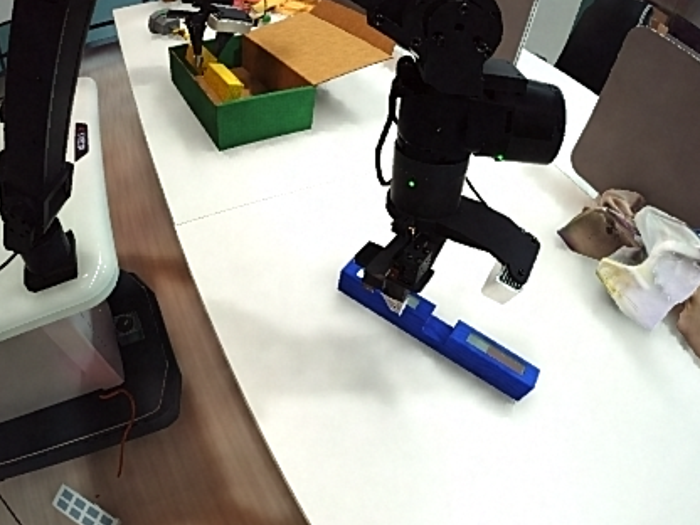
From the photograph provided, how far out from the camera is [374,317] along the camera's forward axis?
1.386ft

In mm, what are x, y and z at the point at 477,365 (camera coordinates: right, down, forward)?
(128, 102, 379)

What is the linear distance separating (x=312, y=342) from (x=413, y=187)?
191 millimetres

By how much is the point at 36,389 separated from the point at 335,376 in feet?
2.78

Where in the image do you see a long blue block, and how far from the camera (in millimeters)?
(419, 323), 391 millimeters

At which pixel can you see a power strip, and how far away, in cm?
(103, 520), 73.2 cm

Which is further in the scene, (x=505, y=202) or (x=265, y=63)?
(x=265, y=63)

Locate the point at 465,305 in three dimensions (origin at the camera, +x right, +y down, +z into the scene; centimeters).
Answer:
(13.4, 4.9, 45.2)

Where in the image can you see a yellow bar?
(216, 79)

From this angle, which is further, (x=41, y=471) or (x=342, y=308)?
(x=41, y=471)

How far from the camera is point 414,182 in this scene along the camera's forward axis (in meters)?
0.28

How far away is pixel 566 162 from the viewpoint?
2.440 ft

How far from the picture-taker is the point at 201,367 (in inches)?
43.62

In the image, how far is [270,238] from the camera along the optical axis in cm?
47.4

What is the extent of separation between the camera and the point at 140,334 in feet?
3.18

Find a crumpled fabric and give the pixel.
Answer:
[653,265]

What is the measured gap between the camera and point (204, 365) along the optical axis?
111.4 cm

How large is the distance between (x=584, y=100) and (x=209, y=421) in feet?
4.96

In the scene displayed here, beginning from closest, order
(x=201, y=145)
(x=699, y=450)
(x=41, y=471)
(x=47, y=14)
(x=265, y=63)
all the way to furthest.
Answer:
1. (x=47, y=14)
2. (x=699, y=450)
3. (x=201, y=145)
4. (x=265, y=63)
5. (x=41, y=471)

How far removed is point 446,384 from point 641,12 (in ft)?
5.65

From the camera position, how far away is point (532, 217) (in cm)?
58.8
